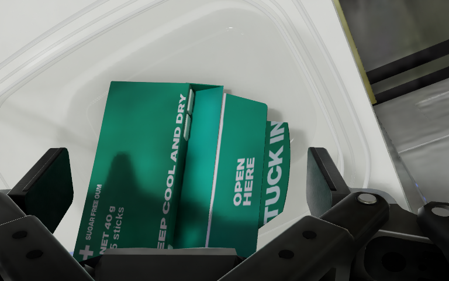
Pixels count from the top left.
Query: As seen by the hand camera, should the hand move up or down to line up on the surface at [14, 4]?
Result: up
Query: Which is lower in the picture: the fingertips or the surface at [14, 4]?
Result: the fingertips
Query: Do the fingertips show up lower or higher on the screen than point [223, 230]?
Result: higher
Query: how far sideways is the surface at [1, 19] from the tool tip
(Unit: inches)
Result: left: 3.9
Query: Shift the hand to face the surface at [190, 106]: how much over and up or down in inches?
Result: left: 0.1; up: 0.3
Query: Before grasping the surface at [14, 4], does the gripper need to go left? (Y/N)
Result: Y
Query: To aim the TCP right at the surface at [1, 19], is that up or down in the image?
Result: up
